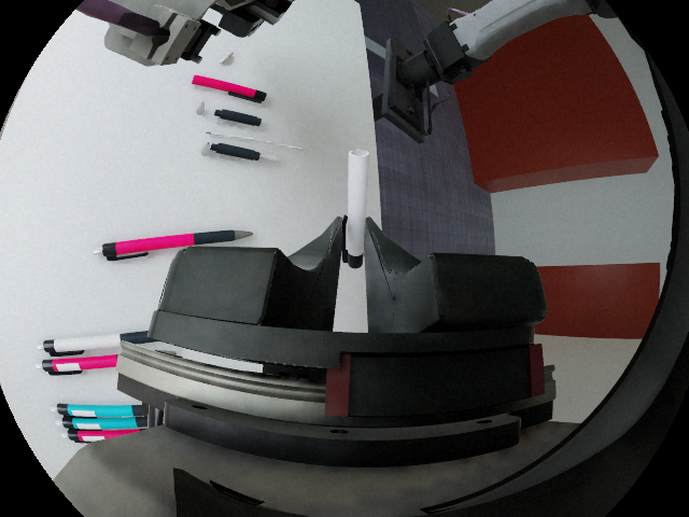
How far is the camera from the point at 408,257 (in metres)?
0.083

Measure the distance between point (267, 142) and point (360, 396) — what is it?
0.248 metres

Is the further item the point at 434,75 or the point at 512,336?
the point at 434,75

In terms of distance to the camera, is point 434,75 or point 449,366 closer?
point 449,366

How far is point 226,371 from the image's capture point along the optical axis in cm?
3.3

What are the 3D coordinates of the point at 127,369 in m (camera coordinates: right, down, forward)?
(-0.040, 0.020, 0.031)

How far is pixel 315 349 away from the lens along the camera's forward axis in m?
0.028

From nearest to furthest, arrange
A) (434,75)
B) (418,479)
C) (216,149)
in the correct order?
(418,479)
(216,149)
(434,75)

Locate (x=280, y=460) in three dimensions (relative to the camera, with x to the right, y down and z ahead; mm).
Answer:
(-7, 23, 22)

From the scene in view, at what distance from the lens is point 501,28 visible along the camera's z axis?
0.174 meters

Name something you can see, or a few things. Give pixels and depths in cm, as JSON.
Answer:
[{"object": "pink pen barrel", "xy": [224, 85], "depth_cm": 18.5}, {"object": "white pen barrel", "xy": [353, 256], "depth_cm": 16.0}]

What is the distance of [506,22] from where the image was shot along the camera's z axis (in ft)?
0.526

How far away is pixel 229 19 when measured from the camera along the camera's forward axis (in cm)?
9.0

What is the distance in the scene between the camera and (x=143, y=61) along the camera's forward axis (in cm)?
6.6

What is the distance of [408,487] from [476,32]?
1.318 ft

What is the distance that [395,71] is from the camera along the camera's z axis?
1.119ft

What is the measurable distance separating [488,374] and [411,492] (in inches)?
0.74

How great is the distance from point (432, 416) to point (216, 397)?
0.103 ft
